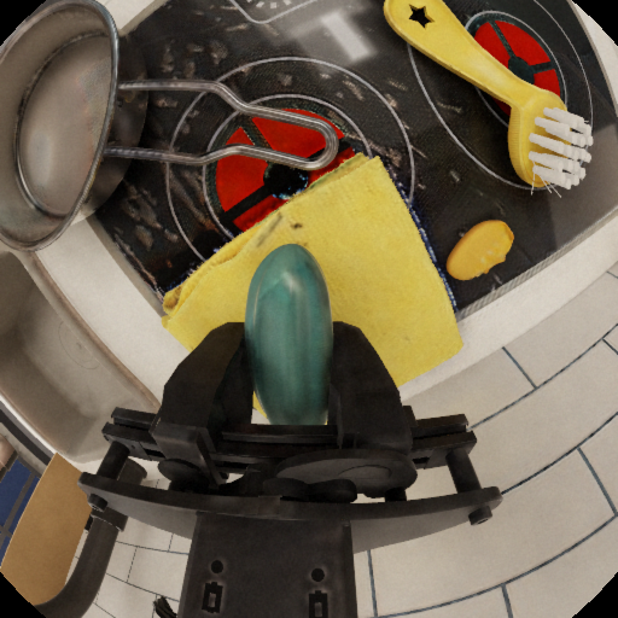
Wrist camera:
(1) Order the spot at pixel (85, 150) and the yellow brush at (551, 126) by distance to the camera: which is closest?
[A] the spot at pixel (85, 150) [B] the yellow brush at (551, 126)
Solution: [B]
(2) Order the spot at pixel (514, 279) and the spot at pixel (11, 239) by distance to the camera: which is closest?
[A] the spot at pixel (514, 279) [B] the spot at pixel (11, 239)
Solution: [B]
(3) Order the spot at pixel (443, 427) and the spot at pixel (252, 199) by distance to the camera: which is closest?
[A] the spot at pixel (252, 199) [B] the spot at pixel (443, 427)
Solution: [B]
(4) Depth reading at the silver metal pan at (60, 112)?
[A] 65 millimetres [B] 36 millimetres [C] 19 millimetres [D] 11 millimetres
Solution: [A]
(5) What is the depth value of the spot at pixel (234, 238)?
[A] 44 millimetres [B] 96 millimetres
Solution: [B]
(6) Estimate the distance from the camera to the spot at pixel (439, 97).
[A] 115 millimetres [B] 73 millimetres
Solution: [B]
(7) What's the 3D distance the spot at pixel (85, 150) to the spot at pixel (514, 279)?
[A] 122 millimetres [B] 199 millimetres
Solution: [B]
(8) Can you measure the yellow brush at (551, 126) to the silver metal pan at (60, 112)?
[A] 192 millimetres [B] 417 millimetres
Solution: [A]
